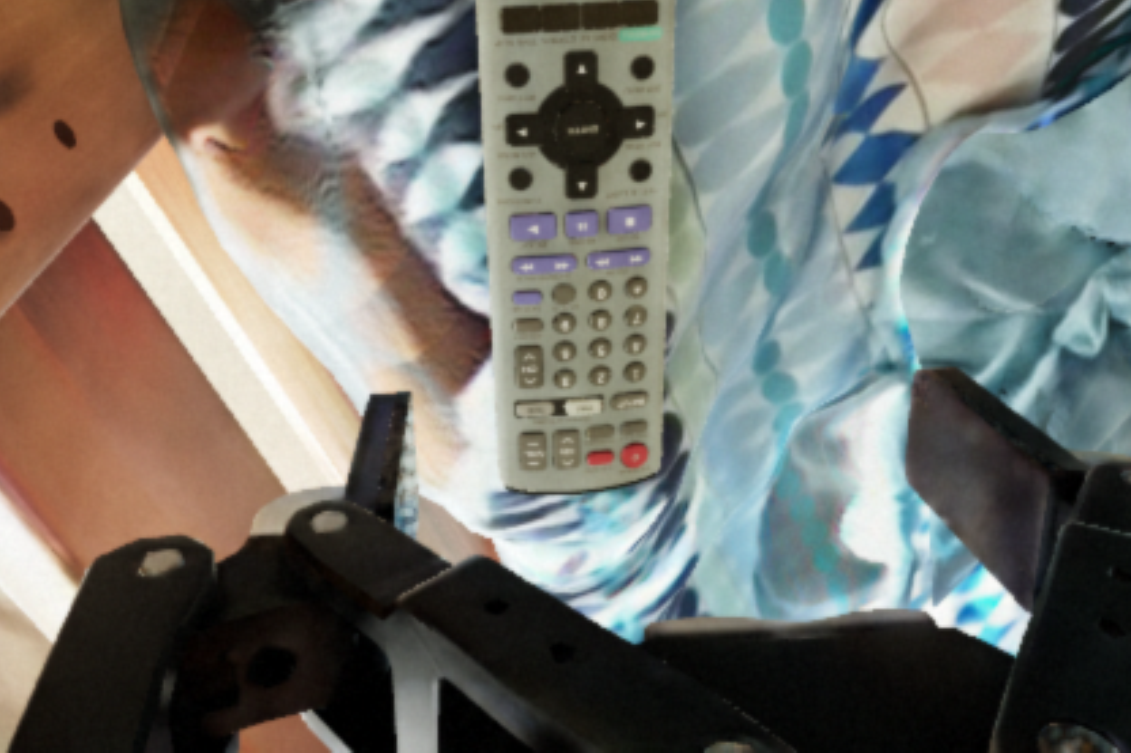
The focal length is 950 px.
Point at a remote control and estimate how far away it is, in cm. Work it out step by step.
Pixel: (577, 357)
Endpoints: (484, 148), (670, 148)
Size in the image = 670 − 484 = 186 px
Real size ≈ 5.0 cm
Distance = focal length × real size / size in the image = 950 × 5.0 / 186 = 25.5 cm
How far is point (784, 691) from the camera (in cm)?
8.7
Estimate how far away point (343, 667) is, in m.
0.112
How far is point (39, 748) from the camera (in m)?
0.080
